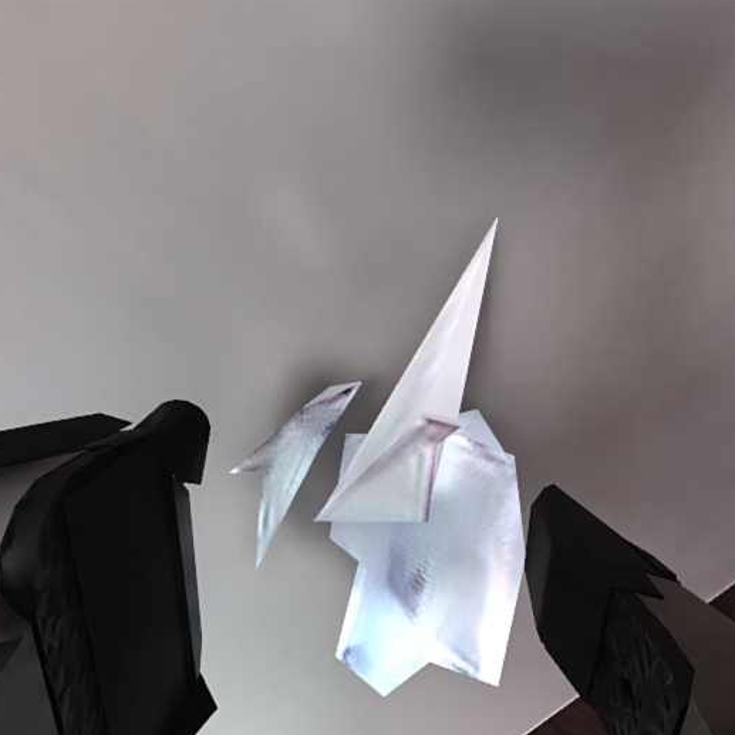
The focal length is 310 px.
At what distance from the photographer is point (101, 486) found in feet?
0.110

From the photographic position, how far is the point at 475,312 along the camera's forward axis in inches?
2.59

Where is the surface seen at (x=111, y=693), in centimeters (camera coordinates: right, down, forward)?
(-3.3, 4.2, 3.3)

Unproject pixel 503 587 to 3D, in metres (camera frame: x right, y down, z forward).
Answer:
(0.033, 0.055, 0.074)

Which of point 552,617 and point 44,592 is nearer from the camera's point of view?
point 44,592

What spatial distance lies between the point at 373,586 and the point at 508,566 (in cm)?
3.6

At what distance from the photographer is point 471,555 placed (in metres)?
0.075

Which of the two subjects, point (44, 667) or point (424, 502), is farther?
point (424, 502)

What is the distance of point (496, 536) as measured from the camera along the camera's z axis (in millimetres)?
74

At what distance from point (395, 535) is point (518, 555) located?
2.9 centimetres

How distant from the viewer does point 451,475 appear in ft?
0.246

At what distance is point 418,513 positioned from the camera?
0.064 meters

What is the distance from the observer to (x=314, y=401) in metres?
0.083

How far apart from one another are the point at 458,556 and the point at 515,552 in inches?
0.52

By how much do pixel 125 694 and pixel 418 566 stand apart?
2.50 inches

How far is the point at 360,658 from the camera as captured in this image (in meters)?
0.085

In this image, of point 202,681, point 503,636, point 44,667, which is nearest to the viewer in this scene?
point 44,667
